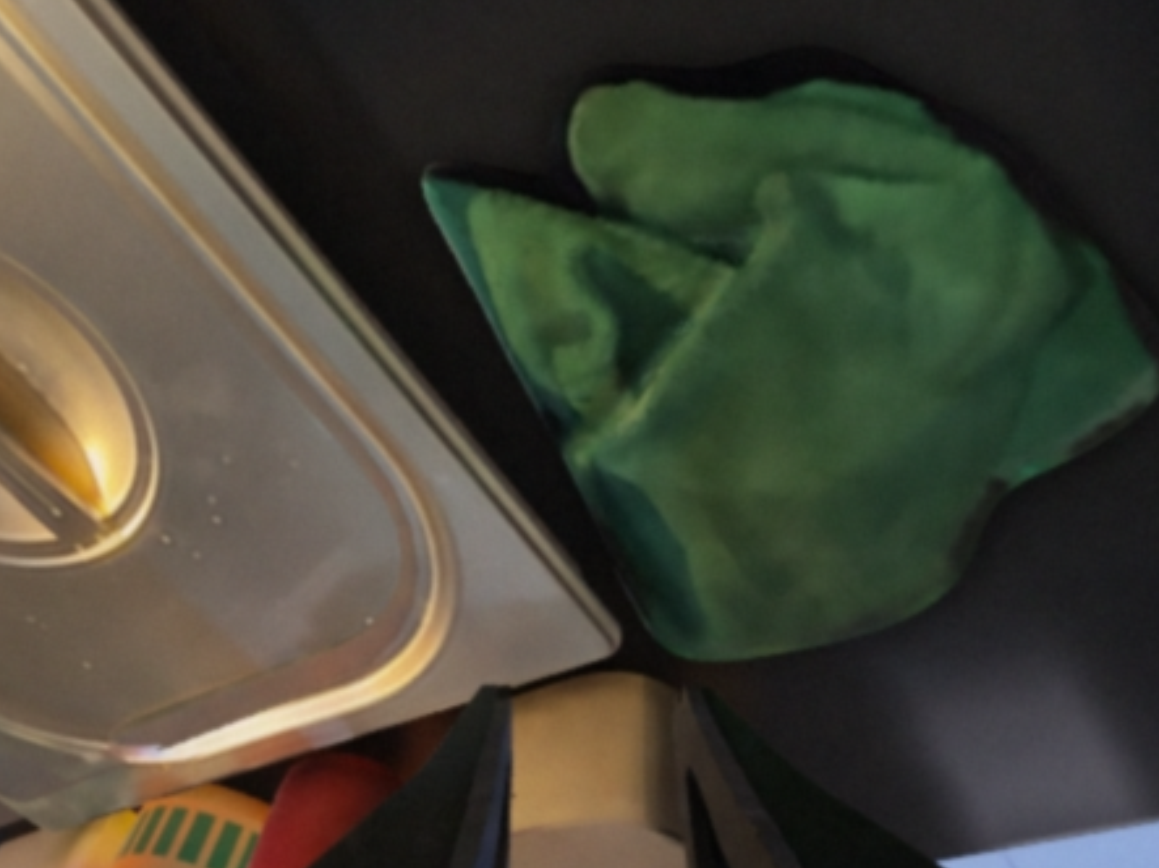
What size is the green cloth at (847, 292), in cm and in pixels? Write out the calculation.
Real size ≈ 13.5 cm
Edges: (557, 441), (1051, 189)
Size in pixels = √((1051 − 557)² + (441 − 189)²) = 555 px
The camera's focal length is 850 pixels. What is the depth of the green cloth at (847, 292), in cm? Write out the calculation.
Distance from the camera = focal length × real size ÷ size in pixels = 850 × 13.5 ÷ 555 = 20.7 cm
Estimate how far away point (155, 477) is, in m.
0.255
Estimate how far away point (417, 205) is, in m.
0.215
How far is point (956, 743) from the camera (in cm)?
29.7
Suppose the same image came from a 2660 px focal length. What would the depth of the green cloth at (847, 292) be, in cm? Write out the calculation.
Distance from the camera = focal length × real size ÷ size in pixels = 2660 × 13.5 ÷ 555 = 64.7 cm
